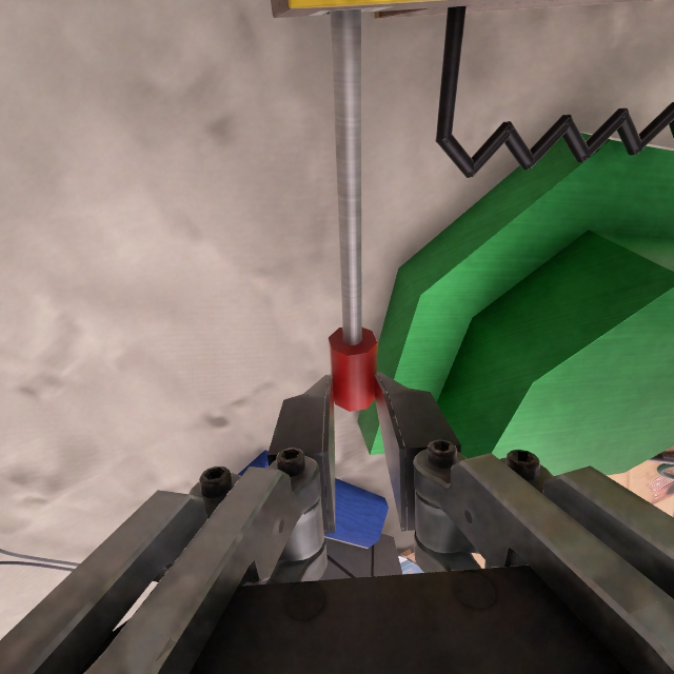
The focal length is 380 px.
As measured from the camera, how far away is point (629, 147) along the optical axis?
0.114 meters

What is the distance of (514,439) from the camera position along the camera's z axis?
0.480ft

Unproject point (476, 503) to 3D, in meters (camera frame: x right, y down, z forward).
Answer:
(0.020, 0.024, 0.056)

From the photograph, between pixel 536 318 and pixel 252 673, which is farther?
pixel 536 318

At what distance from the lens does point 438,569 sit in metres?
0.070

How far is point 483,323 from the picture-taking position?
0.153m

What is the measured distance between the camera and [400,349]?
162 millimetres

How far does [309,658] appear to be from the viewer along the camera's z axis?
3.9 centimetres

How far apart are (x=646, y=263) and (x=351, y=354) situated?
0.101m

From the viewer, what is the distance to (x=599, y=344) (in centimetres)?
12.4

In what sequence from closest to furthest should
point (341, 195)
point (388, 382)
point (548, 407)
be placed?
point (341, 195), point (388, 382), point (548, 407)

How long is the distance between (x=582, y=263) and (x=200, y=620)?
0.155 m

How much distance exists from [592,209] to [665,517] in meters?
0.130

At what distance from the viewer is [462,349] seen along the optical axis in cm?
16.5

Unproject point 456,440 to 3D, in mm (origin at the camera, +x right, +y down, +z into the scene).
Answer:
(25, 21, 79)

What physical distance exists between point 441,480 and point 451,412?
0.115 meters

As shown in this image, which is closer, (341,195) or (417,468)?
(417,468)
